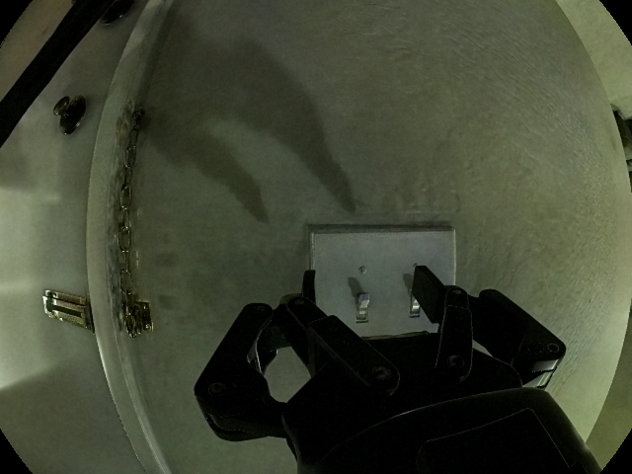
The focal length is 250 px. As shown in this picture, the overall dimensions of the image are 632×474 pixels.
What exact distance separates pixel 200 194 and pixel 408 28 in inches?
11.20

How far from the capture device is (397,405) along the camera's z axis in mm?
60

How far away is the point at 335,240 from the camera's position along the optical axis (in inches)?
7.67

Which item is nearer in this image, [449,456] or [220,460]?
[449,456]

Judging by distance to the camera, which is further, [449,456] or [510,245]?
[510,245]

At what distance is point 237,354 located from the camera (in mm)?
80

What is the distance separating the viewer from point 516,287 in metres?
0.203

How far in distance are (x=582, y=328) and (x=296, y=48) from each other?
1.703ft

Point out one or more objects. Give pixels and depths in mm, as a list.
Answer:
- door chain (136, 117): 181 mm
- dark metal hardware (141, 323): 187 mm

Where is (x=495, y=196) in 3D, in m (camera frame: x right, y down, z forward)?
(0.176, -0.040, 0.205)

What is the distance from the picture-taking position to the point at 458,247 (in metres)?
0.203

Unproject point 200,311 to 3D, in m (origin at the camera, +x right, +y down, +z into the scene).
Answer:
(-0.098, 0.063, 0.195)

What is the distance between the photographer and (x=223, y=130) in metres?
0.199

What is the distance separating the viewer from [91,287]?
0.587 feet

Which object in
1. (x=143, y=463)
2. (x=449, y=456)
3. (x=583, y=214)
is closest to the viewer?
(x=449, y=456)

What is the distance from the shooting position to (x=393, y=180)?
20.2 centimetres

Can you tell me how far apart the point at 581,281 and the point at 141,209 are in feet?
1.737

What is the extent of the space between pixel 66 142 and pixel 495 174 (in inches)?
19.32
